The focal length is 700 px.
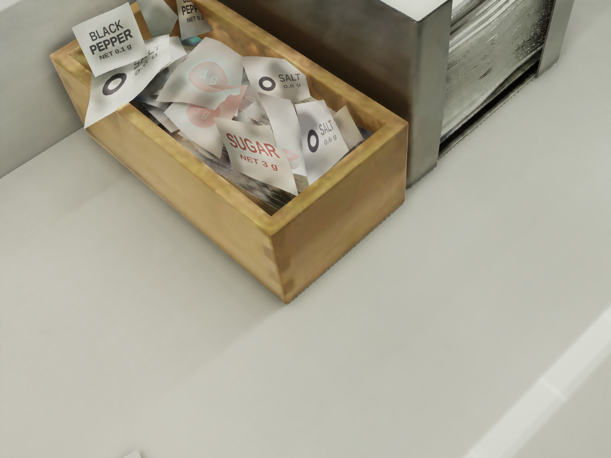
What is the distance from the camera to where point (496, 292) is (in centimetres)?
34.4

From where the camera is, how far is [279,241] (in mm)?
307

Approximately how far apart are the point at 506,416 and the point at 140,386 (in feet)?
0.55

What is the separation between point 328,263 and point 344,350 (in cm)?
4.7

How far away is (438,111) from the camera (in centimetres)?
35.4

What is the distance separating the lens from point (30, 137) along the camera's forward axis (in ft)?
1.35

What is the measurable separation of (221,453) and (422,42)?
20.1 centimetres

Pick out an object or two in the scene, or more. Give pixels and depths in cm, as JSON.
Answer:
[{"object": "small white packet", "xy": [202, 121], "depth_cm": 34.9}, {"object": "sugar packet", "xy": [243, 143], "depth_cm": 33.3}, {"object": "salt packet", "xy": [317, 150], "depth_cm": 32.7}]

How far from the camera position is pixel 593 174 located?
38.0 centimetres

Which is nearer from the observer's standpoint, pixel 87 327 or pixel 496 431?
pixel 496 431

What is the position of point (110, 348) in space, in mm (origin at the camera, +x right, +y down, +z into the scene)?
(-96, 59, 344)

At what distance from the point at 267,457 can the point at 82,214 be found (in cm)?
17.6

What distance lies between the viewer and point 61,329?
0.35 meters

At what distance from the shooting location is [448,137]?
401mm

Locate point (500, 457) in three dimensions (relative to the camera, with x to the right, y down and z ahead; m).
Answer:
(0.083, 0.097, 0.298)

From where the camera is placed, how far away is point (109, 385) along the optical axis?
0.33 metres

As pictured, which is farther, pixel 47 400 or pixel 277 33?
pixel 277 33

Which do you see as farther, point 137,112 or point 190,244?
point 190,244
